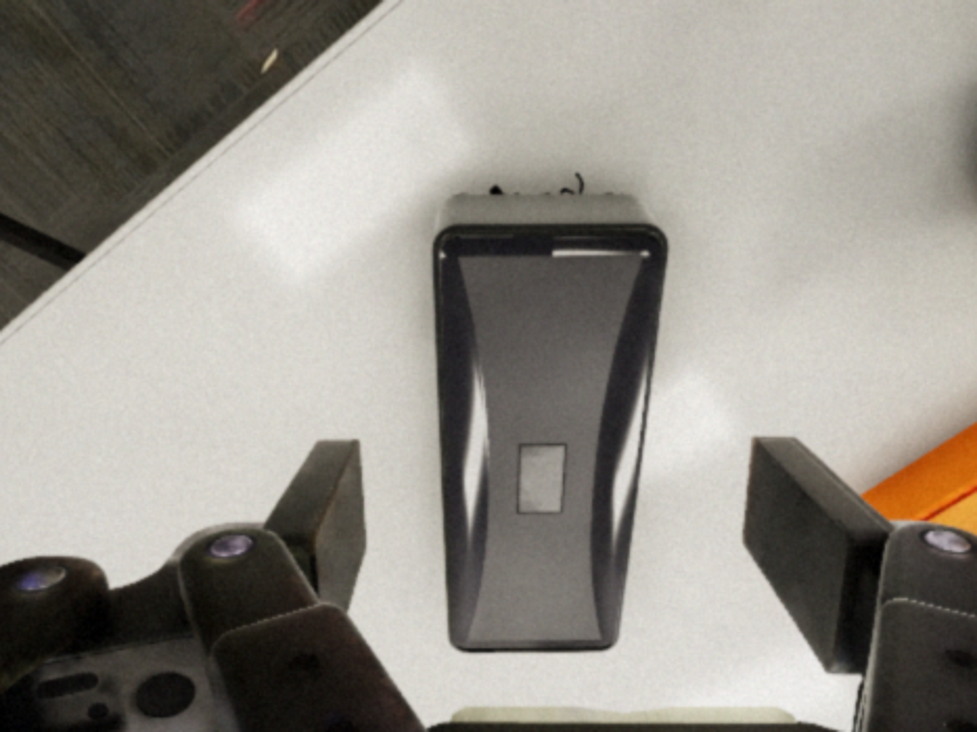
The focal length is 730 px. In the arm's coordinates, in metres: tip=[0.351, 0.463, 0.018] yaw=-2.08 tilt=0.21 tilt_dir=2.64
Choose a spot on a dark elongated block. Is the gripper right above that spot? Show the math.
Dark elongated block: pixel (544, 557)
Going straight down, the gripper lands at: (541, 397)
Gap right in the image ≈ 0.002 m
Gap up in the image ≈ -0.047 m
Image right, in the arm's axes = (cos(yaw), sin(yaw)) = (cos(-2.08), sin(-2.08)) = (-0.487, -0.873)
Image up, in the arm's axes = (-sin(yaw), cos(yaw)) = (0.873, -0.487)
Move = gap right · image right + gap up · image up = 0.002 · (-0.487, -0.873) + (-0.047) · (0.873, -0.487) = (-0.042, 0.021) m
Goal = tip + move = (0.351, 0.463) + (-0.042, 0.021) = (0.309, 0.484) m
Length of the move = √((-0.042)² + 0.021²) = 0.047 m
Lined up (within 0.02 m)? 0.047 ≥ 0.02, so no
